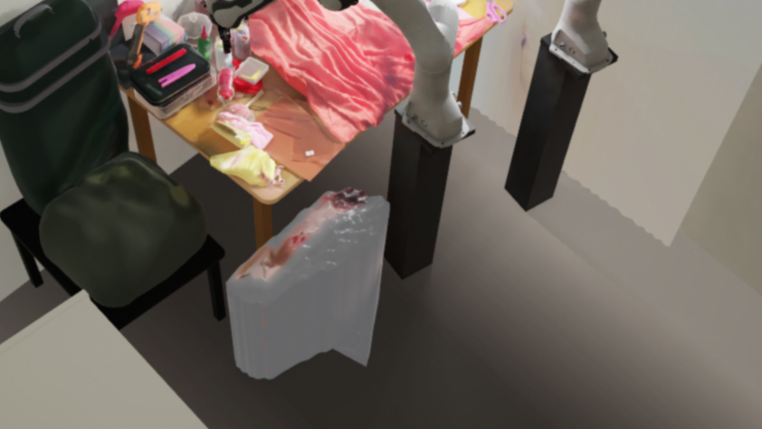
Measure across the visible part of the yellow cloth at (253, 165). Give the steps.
Actual size: about 17.0 cm
Edge pixels: (224, 153), (274, 174)
Size in the image = sqrt((274 - 224)^2 + (174 - 153)^2) = 54 px
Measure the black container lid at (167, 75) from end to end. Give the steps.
Actual size: about 24.1 cm
Edge pixels: (139, 93), (201, 55)
Size in the image = sqrt((201 - 139)^2 + (93 - 55)^2) = 73 px
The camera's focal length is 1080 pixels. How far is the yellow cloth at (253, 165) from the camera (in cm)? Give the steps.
Depth = focal length * actual size / size in the image = 1080 * 17.0 / 54 = 340.0 cm
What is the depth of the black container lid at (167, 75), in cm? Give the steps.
Depth = focal length * actual size / size in the image = 1080 * 24.1 / 73 = 356.5 cm
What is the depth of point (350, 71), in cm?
358.4
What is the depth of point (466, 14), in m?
3.837
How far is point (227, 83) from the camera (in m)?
3.523
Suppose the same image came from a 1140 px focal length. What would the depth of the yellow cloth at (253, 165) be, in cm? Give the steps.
Depth = focal length * actual size / size in the image = 1140 * 17.0 / 54 = 358.9 cm
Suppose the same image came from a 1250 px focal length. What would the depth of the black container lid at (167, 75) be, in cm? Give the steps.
Depth = focal length * actual size / size in the image = 1250 * 24.1 / 73 = 412.7 cm
